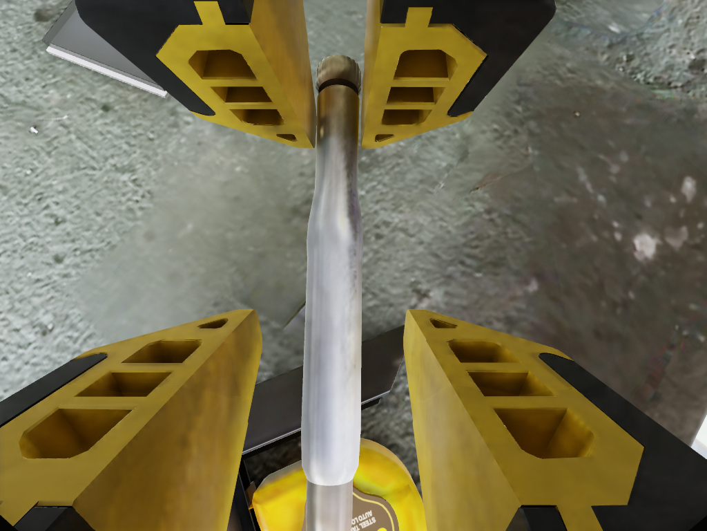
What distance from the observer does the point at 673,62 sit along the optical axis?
9.60 inches

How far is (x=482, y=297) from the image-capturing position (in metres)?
0.206

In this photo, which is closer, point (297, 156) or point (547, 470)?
point (547, 470)

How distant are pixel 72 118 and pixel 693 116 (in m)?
0.403

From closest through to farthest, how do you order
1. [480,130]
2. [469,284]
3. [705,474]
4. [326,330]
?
[705,474] → [326,330] → [469,284] → [480,130]

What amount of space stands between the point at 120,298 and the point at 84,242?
4.3 cm

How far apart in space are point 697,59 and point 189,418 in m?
0.360

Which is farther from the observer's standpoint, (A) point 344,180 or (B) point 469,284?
(B) point 469,284

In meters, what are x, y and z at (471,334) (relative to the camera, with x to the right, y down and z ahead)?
(0.026, 0.015, 0.078)

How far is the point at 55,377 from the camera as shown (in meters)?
0.061

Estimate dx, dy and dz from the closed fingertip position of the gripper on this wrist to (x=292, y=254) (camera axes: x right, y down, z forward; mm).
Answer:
(-30, -23, 112)

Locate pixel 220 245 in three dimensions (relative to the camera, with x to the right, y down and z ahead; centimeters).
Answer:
(-7.9, -1.2, 21.3)

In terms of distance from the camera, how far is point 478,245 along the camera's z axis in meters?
0.213

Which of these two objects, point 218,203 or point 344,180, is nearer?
point 344,180

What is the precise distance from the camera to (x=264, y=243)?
0.213 m

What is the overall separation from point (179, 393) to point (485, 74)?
0.078 m

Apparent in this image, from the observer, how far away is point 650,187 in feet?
0.728

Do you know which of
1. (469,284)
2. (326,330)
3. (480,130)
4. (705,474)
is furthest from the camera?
(480,130)

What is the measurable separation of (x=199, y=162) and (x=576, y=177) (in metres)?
0.235

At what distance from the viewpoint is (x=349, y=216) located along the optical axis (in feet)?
0.331

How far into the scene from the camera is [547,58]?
9.62 inches

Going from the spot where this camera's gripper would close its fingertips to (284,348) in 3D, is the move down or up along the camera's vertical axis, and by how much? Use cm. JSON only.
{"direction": "down", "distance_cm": 2.9}

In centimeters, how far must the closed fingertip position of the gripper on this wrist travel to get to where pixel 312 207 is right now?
3.5

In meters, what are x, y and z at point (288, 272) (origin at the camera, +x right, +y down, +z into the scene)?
(-0.038, 0.004, 0.209)

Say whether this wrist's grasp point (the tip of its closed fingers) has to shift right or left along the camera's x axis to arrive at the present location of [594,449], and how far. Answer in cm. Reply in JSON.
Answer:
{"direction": "right", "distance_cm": 3.5}

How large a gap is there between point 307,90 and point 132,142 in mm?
181

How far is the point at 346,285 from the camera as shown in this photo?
9.7 centimetres
